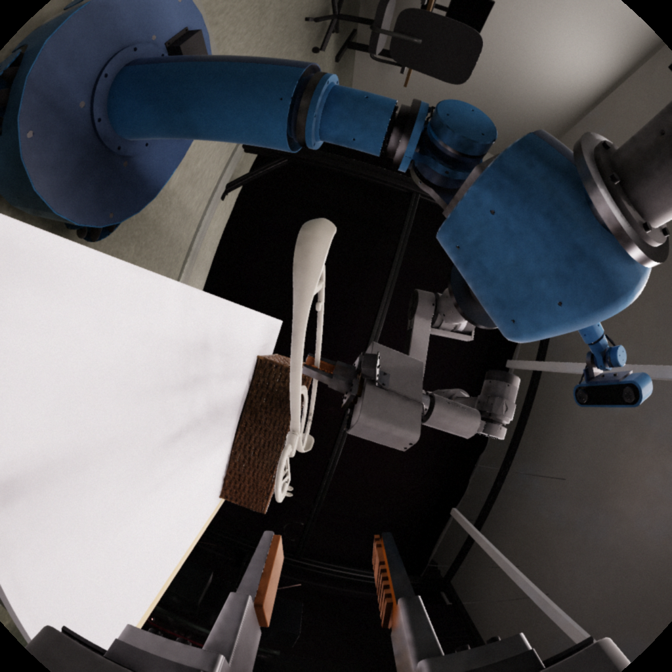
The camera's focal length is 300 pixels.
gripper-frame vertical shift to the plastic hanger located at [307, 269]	up by 13.6 cm
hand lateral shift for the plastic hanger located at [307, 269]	left by 2.0 cm
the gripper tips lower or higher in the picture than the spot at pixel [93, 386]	lower
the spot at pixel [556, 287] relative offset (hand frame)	right by 26.9 cm / up by 13.7 cm / forward by 20.0 cm
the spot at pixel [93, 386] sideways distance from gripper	left by 16.3 cm
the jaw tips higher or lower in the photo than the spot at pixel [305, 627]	higher
